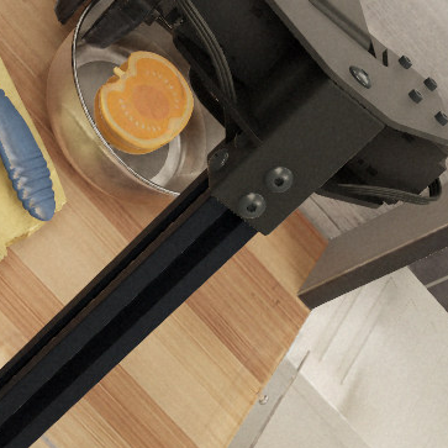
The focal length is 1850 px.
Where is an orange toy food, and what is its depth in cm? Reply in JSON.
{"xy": [126, 101], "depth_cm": 95.2}
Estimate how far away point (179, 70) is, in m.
1.011
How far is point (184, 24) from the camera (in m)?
0.560
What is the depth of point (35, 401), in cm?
61.4
